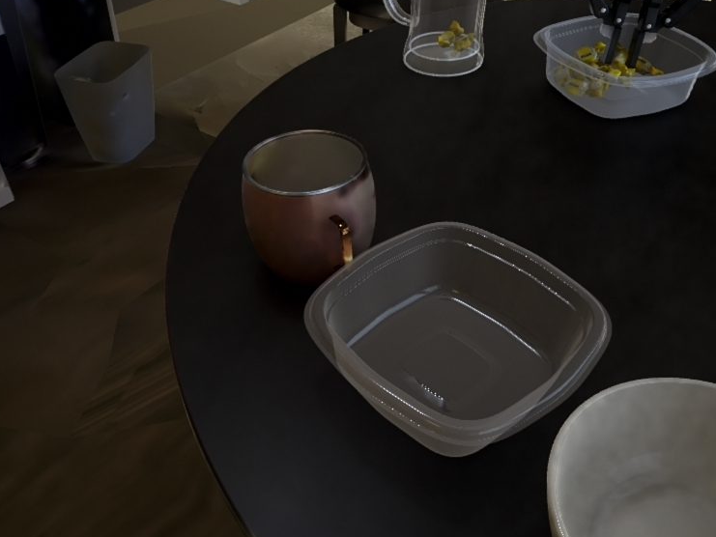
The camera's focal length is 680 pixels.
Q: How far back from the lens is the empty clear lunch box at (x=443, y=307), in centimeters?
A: 52.9 centimeters.
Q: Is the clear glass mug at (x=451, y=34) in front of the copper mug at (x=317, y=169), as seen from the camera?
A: No.
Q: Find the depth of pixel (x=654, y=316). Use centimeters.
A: 52.1 centimeters.
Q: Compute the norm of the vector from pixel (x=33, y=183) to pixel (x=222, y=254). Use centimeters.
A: 165.9 centimeters.
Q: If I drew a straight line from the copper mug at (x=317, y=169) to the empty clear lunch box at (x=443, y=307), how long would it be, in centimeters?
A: 15.6 centimeters.
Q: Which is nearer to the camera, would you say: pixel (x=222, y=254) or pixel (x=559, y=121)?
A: Pixel (x=222, y=254).
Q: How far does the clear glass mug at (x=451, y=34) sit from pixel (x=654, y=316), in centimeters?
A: 43.0 centimeters.
